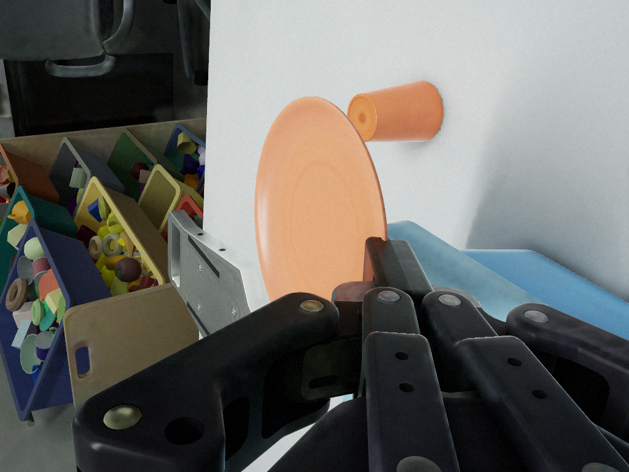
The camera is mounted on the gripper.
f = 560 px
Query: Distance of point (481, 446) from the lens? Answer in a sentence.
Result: The depth of point (481, 446) is 8.7cm.
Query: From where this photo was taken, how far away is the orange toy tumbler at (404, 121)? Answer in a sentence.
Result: In this image, the depth of the orange toy tumbler at (404, 121) is roughly 35.3cm.
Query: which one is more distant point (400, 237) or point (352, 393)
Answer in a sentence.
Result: Of the two, point (400, 237) and point (352, 393), the farther is point (400, 237).
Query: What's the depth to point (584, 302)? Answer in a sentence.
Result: The distance between the lens and point (584, 302) is 27.4cm.
